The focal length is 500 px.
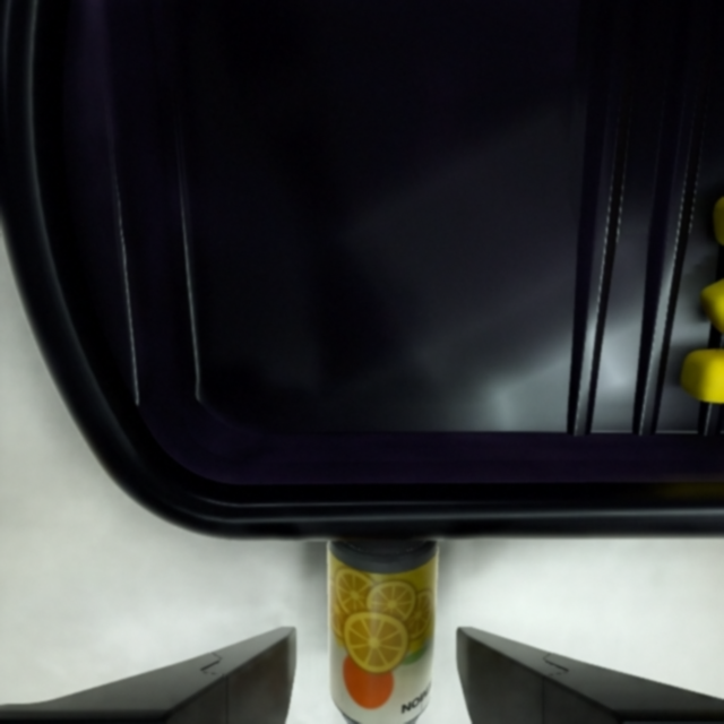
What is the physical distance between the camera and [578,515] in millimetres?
108

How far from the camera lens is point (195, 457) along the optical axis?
0.382ft

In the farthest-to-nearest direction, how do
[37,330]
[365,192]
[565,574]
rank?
[565,574], [365,192], [37,330]

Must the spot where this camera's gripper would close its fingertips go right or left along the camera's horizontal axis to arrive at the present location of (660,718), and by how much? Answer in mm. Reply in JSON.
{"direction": "right", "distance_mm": 33}

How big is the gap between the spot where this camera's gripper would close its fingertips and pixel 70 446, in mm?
98

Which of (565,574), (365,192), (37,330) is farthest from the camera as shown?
(565,574)

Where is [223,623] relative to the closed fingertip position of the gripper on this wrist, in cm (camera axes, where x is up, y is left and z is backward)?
(-0.5, 4.5, -1.8)

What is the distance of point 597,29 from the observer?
11.3 cm

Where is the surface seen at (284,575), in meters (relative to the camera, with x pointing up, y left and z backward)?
(-0.062, 0.023, -0.146)

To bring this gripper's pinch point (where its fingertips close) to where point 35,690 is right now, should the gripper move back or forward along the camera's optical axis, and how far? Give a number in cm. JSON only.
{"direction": "forward", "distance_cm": 2.3}

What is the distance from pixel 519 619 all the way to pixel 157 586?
0.108m

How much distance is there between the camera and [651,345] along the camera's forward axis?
12.8cm

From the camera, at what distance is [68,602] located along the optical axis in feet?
0.486

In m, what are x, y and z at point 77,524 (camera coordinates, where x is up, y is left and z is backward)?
(-0.046, 0.081, -0.143)

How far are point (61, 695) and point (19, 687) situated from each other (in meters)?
0.013

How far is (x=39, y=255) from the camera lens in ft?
0.313

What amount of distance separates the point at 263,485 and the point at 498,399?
0.064m

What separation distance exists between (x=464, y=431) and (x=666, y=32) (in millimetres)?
105

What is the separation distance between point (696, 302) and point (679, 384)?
2.1 centimetres

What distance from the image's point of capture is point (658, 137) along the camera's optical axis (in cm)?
11.8

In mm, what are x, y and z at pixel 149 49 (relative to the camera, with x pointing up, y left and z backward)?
(68, 46, -109)

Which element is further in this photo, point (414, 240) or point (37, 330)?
point (414, 240)

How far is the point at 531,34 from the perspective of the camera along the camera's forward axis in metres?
0.114

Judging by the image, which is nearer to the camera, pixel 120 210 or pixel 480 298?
pixel 120 210

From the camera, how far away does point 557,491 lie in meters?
0.111

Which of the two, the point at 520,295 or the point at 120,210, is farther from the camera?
the point at 520,295

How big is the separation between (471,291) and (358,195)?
3.7 cm
